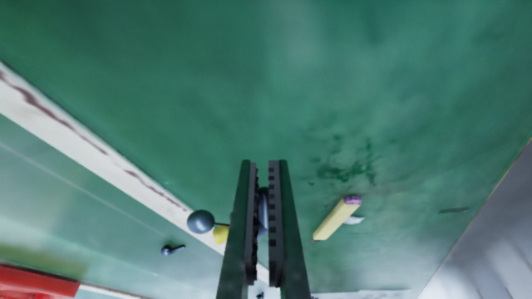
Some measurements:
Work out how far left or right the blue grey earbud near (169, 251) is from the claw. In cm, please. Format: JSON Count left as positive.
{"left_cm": 14}
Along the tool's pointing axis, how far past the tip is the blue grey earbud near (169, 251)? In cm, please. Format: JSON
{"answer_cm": 8}
